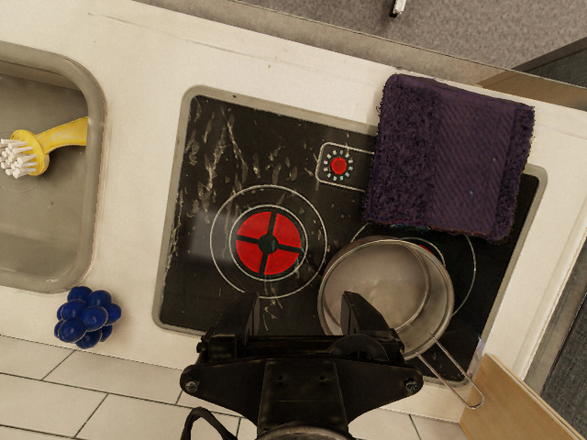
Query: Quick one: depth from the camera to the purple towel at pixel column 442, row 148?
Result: 20.9 centimeters
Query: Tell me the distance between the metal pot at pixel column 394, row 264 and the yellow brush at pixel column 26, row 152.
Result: 34.1 centimeters
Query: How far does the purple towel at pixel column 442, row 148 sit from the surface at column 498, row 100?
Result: 5.6 centimeters
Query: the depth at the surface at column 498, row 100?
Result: 21.5 centimeters
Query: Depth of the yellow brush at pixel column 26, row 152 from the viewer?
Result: 27.5 centimeters
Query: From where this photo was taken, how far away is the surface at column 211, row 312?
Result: 24.7 centimeters
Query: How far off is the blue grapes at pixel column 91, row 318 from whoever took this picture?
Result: 22.3 centimeters
